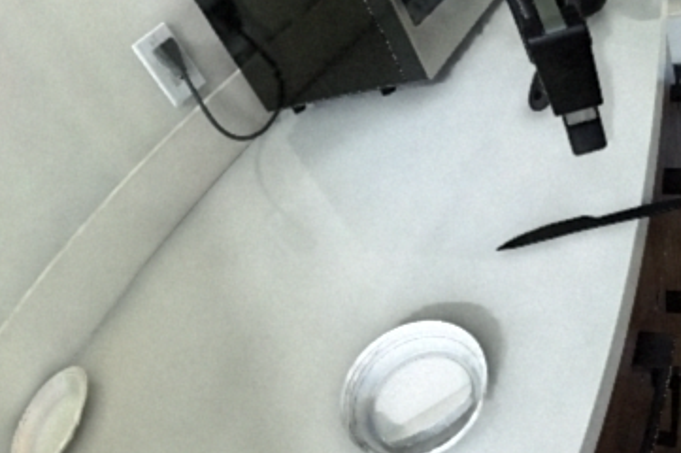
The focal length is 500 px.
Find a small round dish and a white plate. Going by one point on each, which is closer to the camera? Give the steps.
Small round dish: pixel (380, 410), depth ≈ 29.8 cm
White plate: pixel (40, 450), depth ≈ 43.1 cm
Depths: 29.8 < 43.1
Closer: small round dish
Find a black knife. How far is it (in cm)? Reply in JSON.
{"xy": [531, 236], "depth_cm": 34.5}
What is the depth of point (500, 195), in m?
0.398
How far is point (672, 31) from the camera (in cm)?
62.8
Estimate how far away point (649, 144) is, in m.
0.361
